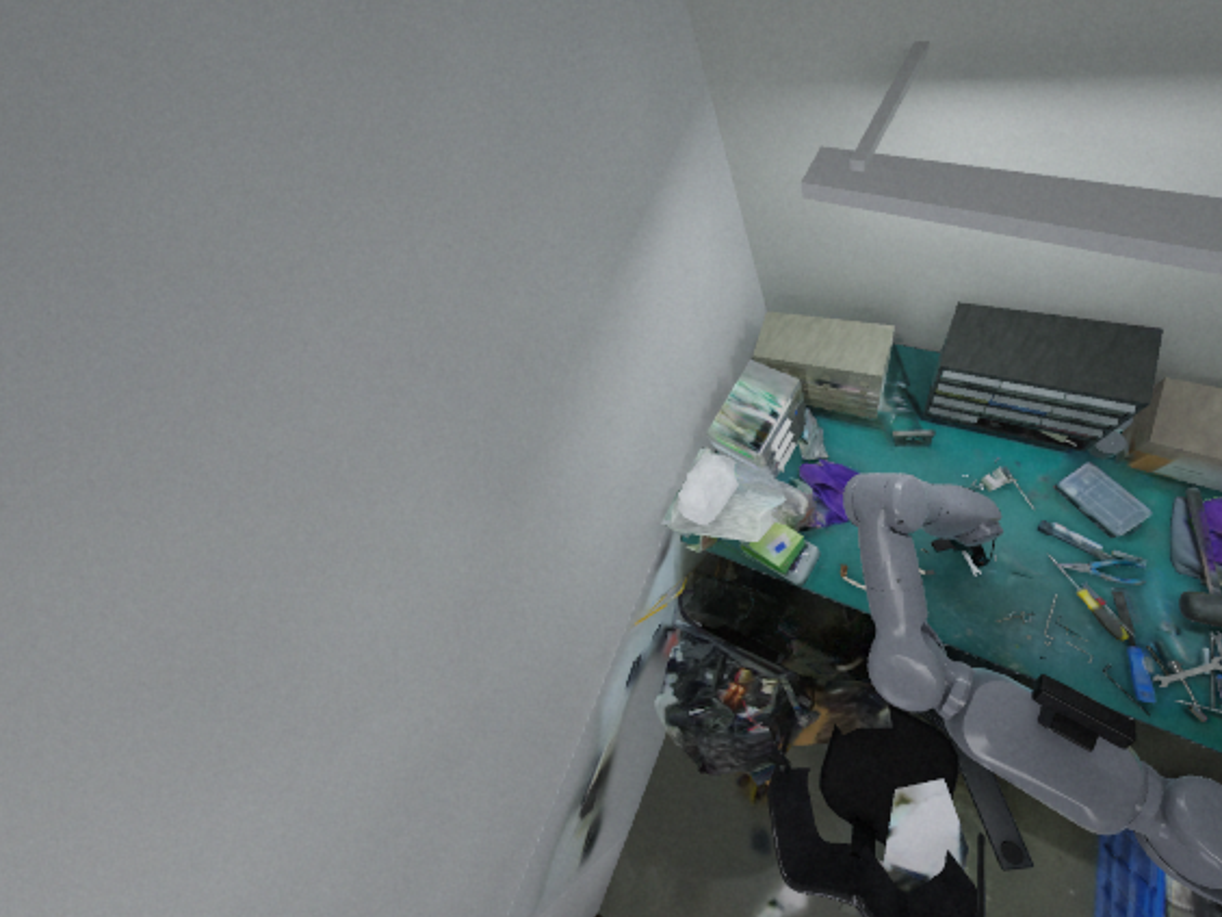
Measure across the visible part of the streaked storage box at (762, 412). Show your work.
Physical size ~ 25.3 cm
Endpoints: (741, 463), (780, 373)
Size in pixels = sqrt((780 - 741)**2 + (463 - 373)**2) = 98 px
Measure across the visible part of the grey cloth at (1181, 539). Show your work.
Physical size ~ 16.1 cm
Endpoints: (1172, 503), (1190, 576)
Size in pixels = sqrt((1190 - 1172)**2 + (576 - 503)**2) = 75 px
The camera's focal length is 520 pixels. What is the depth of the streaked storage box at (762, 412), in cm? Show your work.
Depth = focal length * physical size / size in pixels = 520 * 25.3 / 98 = 134.2 cm
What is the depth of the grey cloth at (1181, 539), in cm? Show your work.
Depth = focal length * physical size / size in pixels = 520 * 16.1 / 75 = 111.6 cm
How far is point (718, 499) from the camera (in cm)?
131.5
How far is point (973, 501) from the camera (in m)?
1.000
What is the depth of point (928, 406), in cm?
139.1
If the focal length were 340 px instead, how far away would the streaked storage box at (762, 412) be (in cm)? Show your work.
Depth = focal length * physical size / size in pixels = 340 * 25.3 / 98 = 87.8 cm
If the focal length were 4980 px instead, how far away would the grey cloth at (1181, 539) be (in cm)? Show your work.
Depth = focal length * physical size / size in pixels = 4980 * 16.1 / 75 = 1069.0 cm
